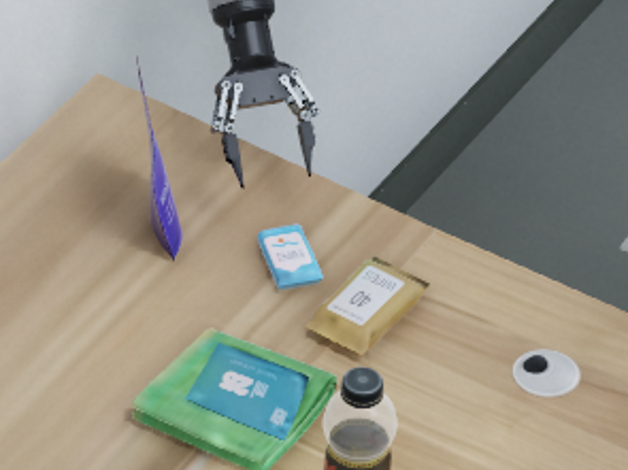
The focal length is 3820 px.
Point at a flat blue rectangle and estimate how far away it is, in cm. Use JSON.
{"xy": [279, 390], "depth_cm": 394.4}
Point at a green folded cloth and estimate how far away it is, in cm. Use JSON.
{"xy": [201, 426], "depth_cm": 390.8}
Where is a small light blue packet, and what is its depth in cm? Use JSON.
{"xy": [282, 245], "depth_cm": 413.3}
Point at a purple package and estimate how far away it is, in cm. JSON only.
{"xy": [162, 198], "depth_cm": 410.3}
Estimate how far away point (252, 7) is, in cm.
412.5
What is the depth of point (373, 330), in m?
4.025
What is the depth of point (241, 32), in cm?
413.1
